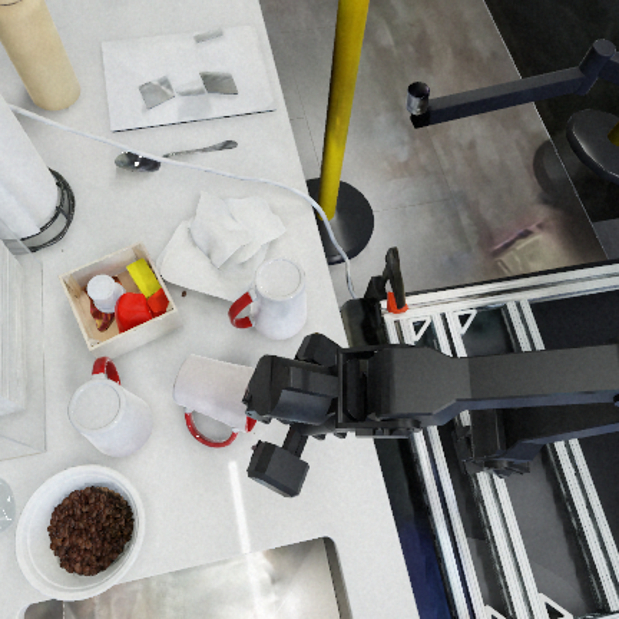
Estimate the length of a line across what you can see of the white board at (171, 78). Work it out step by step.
Actual size ~ 29.9 cm
Opposite edges: (106, 87), (264, 66)
Size in the image = sqrt((264 - 106)**2 + (87 - 66)**2) = 159 px
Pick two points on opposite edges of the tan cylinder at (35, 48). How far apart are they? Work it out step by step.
Actual size ~ 8.8 cm
Opposite edges: (11, 60), (60, 36)
Size in the image = sqrt((60 - 11)**2 + (60 - 36)**2) = 55 px
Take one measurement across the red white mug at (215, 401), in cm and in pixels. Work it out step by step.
Actual size ~ 12.1 cm
Opposite edges: (205, 445), (224, 362)
Size in the image = sqrt((224 - 205)**2 + (445 - 362)**2) = 85 px
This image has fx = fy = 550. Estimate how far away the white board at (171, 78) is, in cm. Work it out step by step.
Distance from the camera = focal length * actual size / size in the image = 550 * 29.9 / 159 = 103.4 cm
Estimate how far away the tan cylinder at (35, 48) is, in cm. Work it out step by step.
Distance from the camera = focal length * actual size / size in the image = 550 * 8.8 / 55 = 88.0 cm
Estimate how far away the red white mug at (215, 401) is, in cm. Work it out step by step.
Distance from the camera = focal length * actual size / size in the image = 550 * 12.1 / 85 = 78.3 cm
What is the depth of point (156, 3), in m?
1.110
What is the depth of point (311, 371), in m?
0.489
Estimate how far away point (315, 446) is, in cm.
77.8
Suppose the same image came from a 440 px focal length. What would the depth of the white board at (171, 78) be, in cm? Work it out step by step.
Distance from the camera = focal length * actual size / size in the image = 440 * 29.9 / 159 = 82.7 cm
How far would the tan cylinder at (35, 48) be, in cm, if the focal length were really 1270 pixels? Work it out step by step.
Distance from the camera = focal length * actual size / size in the image = 1270 * 8.8 / 55 = 203.2 cm
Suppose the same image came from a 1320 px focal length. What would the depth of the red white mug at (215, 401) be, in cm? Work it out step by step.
Distance from the camera = focal length * actual size / size in the image = 1320 * 12.1 / 85 = 187.9 cm
